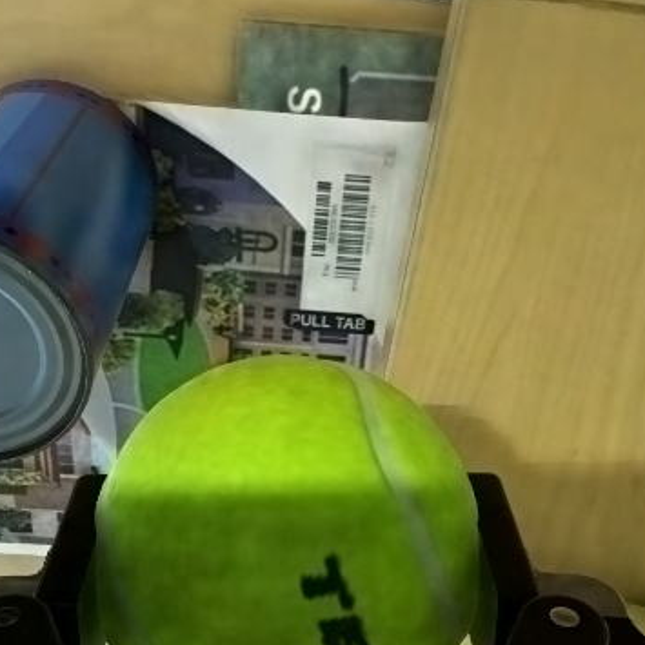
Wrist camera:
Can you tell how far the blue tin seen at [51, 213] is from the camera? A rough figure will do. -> 24 centimetres
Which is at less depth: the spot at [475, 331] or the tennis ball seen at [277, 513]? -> the tennis ball seen at [277, 513]
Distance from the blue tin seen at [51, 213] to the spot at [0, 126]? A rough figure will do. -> 5 centimetres
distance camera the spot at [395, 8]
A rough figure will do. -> 30 centimetres
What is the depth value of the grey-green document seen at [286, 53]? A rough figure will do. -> 31 centimetres
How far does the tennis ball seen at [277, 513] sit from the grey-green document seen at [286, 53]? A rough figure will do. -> 21 centimetres
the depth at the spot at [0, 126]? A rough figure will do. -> 27 centimetres
